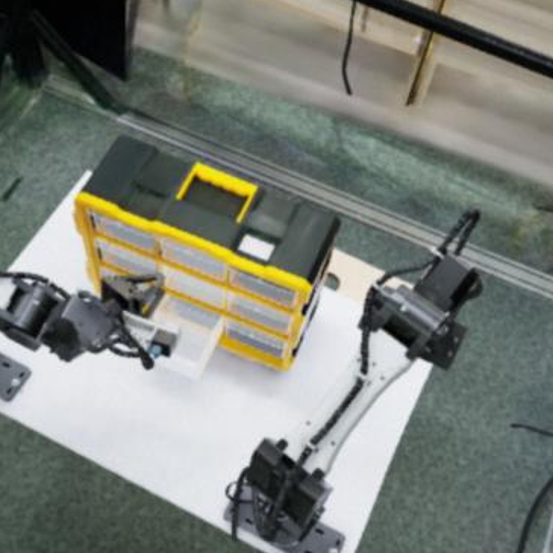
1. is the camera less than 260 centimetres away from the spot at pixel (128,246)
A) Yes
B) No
A
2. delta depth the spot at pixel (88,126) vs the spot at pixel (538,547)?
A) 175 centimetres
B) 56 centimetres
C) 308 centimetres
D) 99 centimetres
B
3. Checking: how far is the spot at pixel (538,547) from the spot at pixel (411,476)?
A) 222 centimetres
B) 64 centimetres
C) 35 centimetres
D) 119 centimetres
C
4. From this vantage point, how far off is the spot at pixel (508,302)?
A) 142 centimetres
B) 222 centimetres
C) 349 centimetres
B
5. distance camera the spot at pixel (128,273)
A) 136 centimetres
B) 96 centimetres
A
